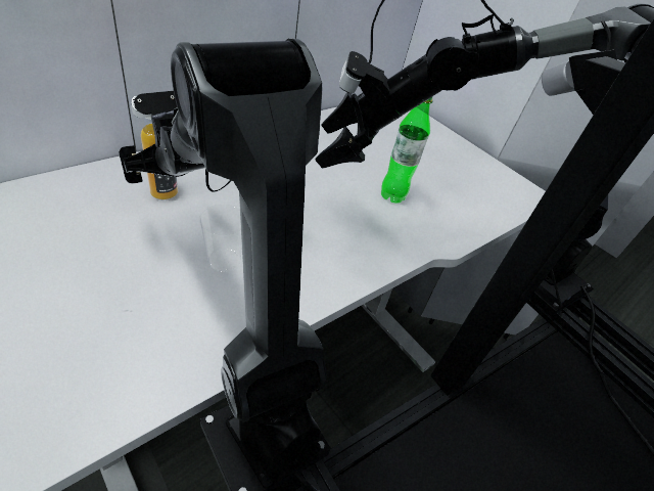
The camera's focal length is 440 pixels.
**Question:** Does the transparent cup located at x=216, y=217 lie beyond 60 inches of the camera?
**Answer:** No

**Question:** How much more remote from the camera is the green soda bottle located at x=403, y=158 than point x=542, y=400, in inches? Reply in plain English.
**Answer:** 8.1 inches more distance.

**Question:** For point x=351, y=368 and the black cable located at x=594, y=315, whose distance to the camera is larger? Reply in plain English.
**Answer:** Point x=351, y=368 lies farther out.

**Question:** How long would a straight line from the transparent cup located at x=216, y=217 to the black cable located at x=594, y=315 be, in inches? Reply in plain English.
**Answer:** 26.5 inches or so.

**Question:** Range to point x=605, y=359, in inches? Reply in plain English.
**Answer:** Depth: 29.0 inches.

**Question:** From the camera's viewpoint, is point x=534, y=36 closer in than point x=578, y=270?
**Answer:** Yes

**Question:** Determine the distance from point x=534, y=36 to point x=335, y=423. I need it in inches. Reply in plain English.
**Answer:** The distance is about 45.9 inches.

